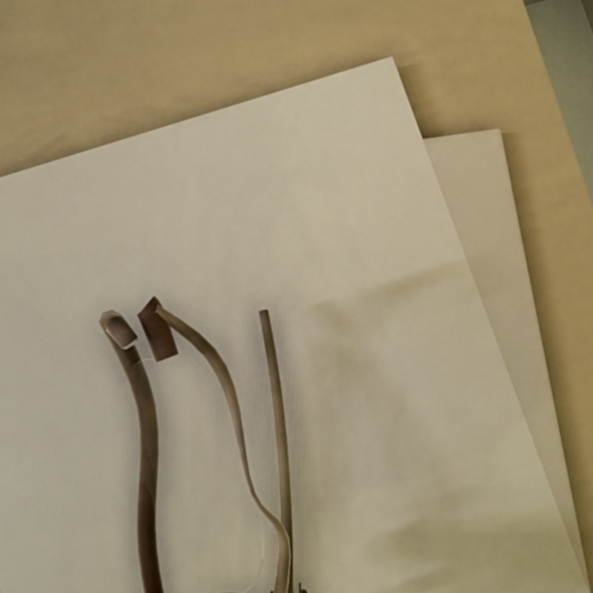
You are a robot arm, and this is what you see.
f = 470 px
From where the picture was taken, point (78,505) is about 11 cm away.
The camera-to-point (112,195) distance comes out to 12 cm.
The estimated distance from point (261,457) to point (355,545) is 3 cm.
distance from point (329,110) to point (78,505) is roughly 12 cm
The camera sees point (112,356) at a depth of 12 cm.
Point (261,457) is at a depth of 12 cm.
